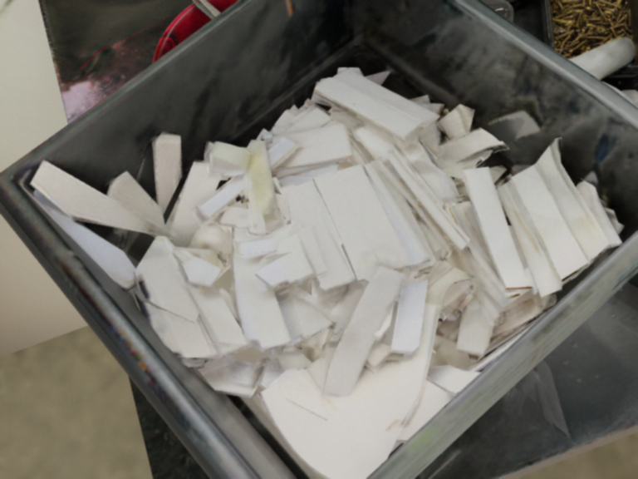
For my lab report, what is the width of the white offcut near (x=361, y=322)?
Answer: 0.023 m
What is the real-world size of the white offcut near (x=361, y=322) at its longest?
Answer: 0.104 m
